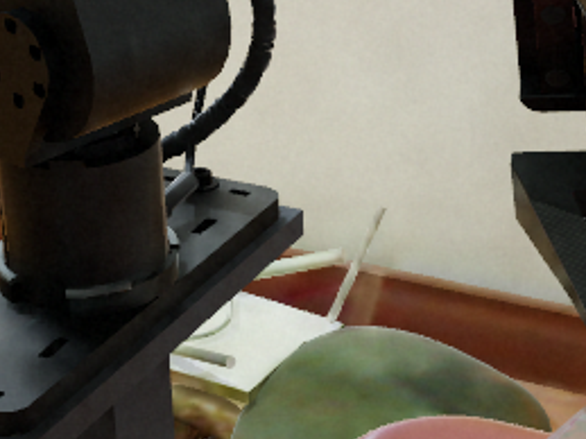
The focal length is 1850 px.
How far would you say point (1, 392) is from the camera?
25.40 inches

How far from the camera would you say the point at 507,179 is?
1.688 m

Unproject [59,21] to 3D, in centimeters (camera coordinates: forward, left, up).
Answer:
(62.8, 7.8, 6.6)

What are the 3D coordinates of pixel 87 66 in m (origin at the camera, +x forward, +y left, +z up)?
(0.626, 0.069, 0.051)

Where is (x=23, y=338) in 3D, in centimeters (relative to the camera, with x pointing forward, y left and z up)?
(67.9, 9.7, -4.3)

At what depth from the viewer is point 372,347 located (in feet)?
5.240

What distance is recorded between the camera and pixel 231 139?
1814 mm

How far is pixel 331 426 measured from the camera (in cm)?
150.2

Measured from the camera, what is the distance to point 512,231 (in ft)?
5.605

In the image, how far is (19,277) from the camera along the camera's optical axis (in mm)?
701

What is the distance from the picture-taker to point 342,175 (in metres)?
1.771

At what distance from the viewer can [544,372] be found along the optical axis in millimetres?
1734
